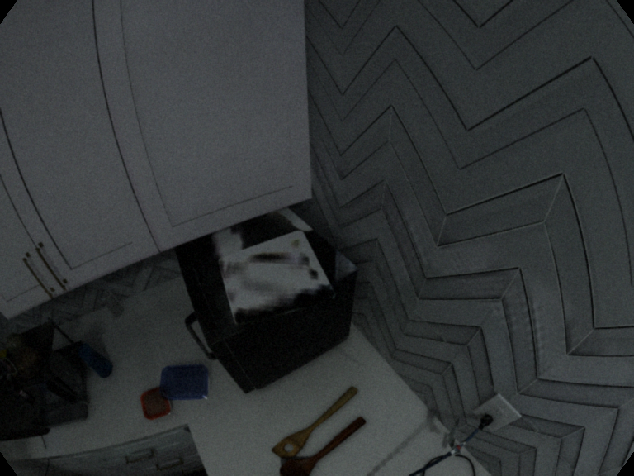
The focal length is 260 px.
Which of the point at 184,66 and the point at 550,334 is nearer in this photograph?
the point at 550,334

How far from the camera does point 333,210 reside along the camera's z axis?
0.720 metres

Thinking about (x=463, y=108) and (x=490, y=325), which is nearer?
(x=463, y=108)

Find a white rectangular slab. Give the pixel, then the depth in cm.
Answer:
[267,267], 58.4 cm

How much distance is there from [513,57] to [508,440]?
706mm

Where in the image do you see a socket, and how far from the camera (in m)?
(501, 414), 0.356 m

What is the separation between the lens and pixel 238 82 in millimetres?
515

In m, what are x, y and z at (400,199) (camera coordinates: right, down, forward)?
(0.158, -0.073, 0.478)

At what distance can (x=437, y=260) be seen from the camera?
445mm

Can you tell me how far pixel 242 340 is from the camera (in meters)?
0.506

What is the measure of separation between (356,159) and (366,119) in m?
0.100

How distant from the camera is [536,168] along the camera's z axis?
0.234 m

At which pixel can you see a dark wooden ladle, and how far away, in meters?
(310,463), 0.506 meters

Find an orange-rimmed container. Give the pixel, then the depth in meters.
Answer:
[153, 402], 0.585 meters

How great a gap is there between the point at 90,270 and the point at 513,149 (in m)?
0.912

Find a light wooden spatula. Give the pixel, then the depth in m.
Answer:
(299,441), 0.556 m

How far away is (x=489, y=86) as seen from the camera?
9.58 inches

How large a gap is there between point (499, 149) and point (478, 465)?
31.16 inches

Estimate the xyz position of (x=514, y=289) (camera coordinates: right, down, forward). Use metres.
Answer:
(0.294, 0.077, 0.310)

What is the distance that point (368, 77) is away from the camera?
420mm

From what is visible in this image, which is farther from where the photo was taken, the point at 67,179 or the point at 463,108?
the point at 67,179

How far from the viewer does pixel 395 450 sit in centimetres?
52.3
